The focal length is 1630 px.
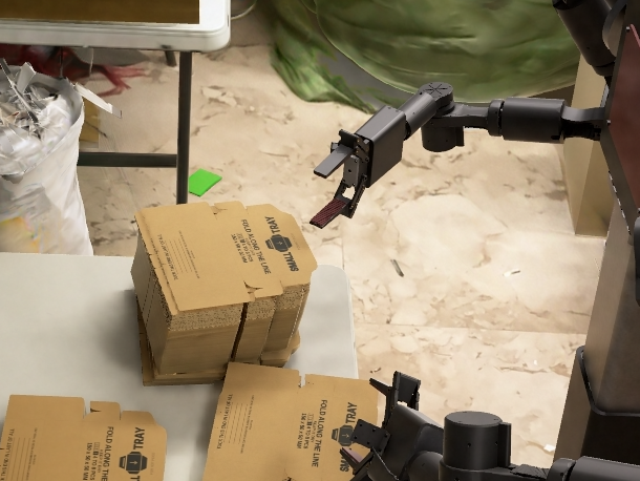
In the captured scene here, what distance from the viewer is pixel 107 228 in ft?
12.964

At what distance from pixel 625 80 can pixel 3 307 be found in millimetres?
988

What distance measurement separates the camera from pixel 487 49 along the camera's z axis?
4224mm

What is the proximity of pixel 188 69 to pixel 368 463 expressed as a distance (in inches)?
62.61

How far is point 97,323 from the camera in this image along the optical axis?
246.6cm

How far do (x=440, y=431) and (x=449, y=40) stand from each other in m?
2.510

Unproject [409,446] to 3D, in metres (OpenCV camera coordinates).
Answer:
(0.100, 0.229, 1.815)

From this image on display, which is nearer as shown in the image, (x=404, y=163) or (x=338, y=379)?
(x=338, y=379)

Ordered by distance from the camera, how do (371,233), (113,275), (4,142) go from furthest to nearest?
(371,233), (4,142), (113,275)

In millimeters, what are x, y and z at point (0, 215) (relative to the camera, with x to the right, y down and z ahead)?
(-596, -46, 3048)

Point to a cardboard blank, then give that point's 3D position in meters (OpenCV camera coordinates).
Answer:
(194, 244), at (-0.183, 0.005, 2.388)

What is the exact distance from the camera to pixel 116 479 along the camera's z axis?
2.152 meters

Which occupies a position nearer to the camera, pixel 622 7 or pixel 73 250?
pixel 622 7

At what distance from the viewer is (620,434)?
2360 mm

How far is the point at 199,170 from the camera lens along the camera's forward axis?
4.183 meters

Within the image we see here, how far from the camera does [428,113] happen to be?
8.615ft

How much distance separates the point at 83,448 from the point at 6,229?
3.203 feet

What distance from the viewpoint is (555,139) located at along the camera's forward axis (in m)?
2.613
